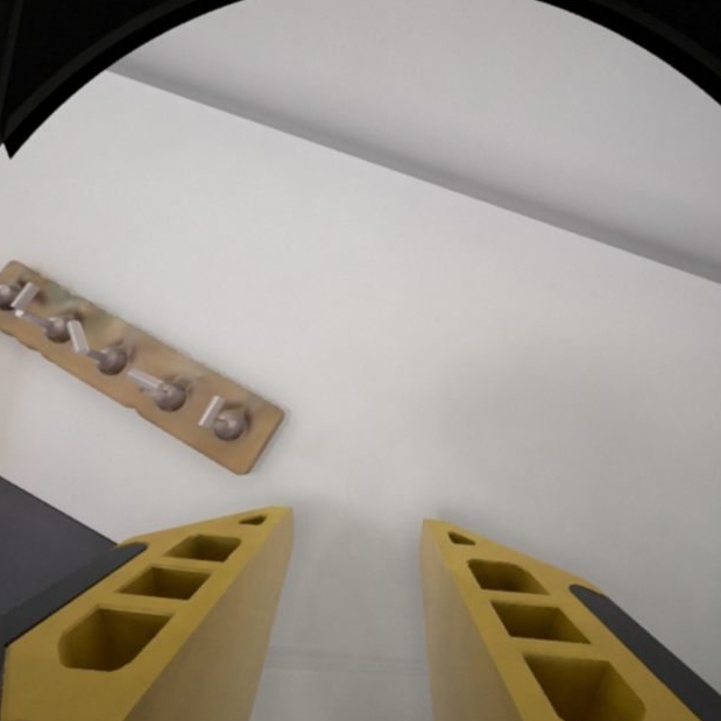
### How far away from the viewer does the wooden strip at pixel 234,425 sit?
approx. 104 mm

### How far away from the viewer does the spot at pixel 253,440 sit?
approx. 106 mm

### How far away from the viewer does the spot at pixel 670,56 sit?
approx. 12 mm

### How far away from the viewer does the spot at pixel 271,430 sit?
approx. 107 mm

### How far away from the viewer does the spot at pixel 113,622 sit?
approx. 48 mm

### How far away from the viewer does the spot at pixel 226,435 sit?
approx. 103 mm

